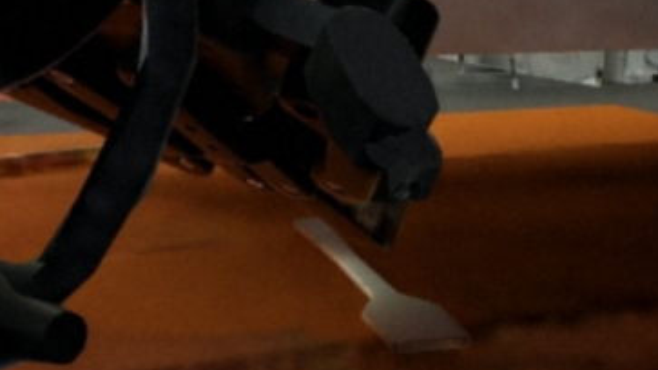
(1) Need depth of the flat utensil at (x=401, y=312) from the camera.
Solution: 34.1 cm.
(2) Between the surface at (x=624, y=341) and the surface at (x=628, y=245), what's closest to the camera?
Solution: The surface at (x=624, y=341).
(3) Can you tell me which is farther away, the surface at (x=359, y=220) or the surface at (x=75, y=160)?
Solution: The surface at (x=75, y=160).
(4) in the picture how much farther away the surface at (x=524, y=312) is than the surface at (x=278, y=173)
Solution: 7.5 cm.
